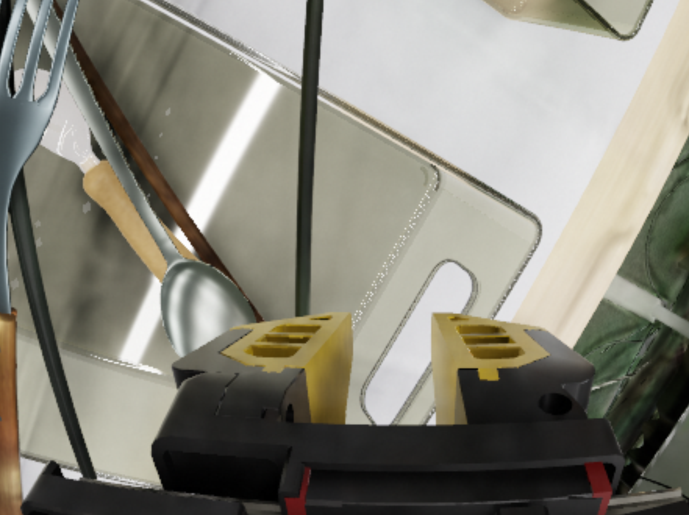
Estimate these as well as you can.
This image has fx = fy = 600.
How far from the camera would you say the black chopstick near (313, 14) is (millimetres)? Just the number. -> 142
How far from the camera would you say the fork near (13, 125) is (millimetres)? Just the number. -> 126
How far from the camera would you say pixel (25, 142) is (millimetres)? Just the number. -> 130
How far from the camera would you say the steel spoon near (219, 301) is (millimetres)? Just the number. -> 242
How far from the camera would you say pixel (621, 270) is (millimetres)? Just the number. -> 1353
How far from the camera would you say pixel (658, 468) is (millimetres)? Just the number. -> 1284
